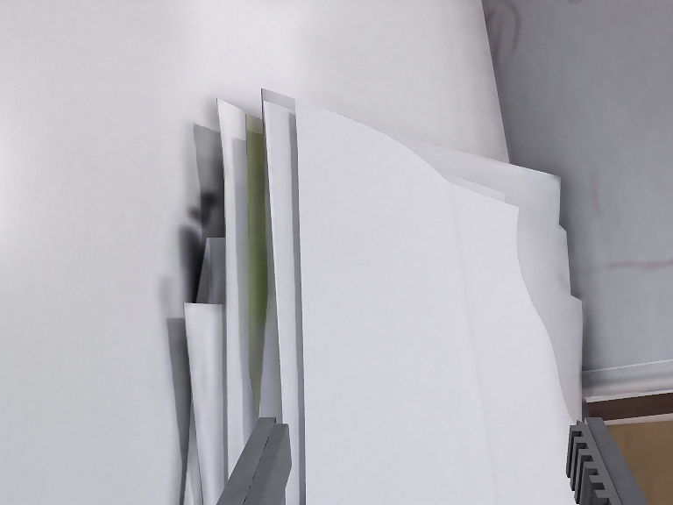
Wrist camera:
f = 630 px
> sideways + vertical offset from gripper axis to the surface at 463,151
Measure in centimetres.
2.3 centimeters right and 1.8 centimeters up, then it's aligned.
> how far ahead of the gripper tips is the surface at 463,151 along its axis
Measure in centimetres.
26.0 centimeters from the fingertips.
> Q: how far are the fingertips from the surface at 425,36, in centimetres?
29.3 centimeters away.
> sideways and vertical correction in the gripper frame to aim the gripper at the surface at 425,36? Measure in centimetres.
To line the gripper up with the surface at 425,36 in its own frame, it should move 0.1 centimeters right and 8.3 centimeters up.
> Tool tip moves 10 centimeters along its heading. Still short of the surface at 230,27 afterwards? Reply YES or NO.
YES
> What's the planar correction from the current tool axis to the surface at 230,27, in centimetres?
Go 8.1 centimeters left and 8.7 centimeters up.
